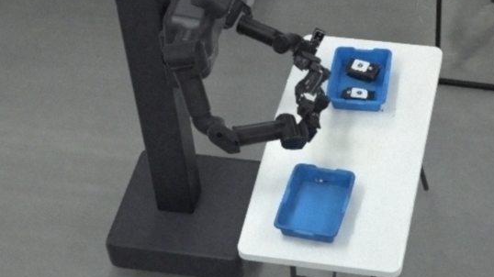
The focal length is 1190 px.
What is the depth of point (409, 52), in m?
4.988
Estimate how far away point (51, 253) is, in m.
5.295
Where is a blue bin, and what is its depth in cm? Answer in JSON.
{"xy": [318, 208], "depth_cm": 442.8}
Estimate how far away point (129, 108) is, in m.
5.890
